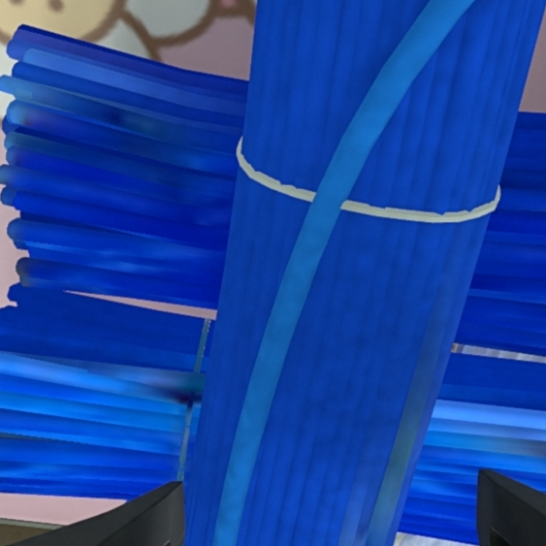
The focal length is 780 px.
Question: Which one is closer up, the point at (506, 448) or the point at (540, 8)?
Answer: The point at (540, 8).

Question: Next, the distance between the point at (365, 16) and the point at (506, 448). (Unit: mm)
Answer: About 148 mm.

Question: Please tell me the depth of the point at (365, 16) as seen from the camera. (Unit: mm)
Answer: About 121 mm.

Question: How far is the point at (209, 359) located from the point at (14, 472) in mm?
Answer: About 82 mm.

